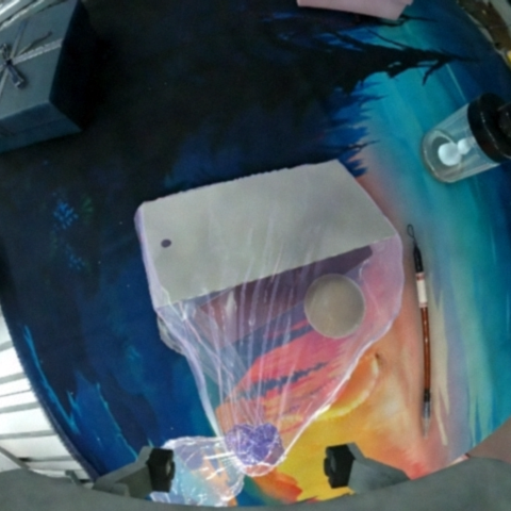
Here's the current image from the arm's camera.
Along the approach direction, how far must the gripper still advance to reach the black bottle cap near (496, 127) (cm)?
3.1cm.
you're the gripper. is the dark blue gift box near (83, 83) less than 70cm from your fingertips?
Yep.
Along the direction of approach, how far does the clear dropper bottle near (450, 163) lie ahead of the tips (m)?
0.098m.
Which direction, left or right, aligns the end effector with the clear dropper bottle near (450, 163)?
Right.
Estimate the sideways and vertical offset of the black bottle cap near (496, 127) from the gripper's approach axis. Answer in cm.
Right by 21.1cm; up by 21.0cm.
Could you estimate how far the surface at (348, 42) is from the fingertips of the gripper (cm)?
41.5cm.
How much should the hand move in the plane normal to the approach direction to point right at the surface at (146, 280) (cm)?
Left by 9.2cm; up by 8.3cm.
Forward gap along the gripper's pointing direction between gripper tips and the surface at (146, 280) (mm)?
145mm.
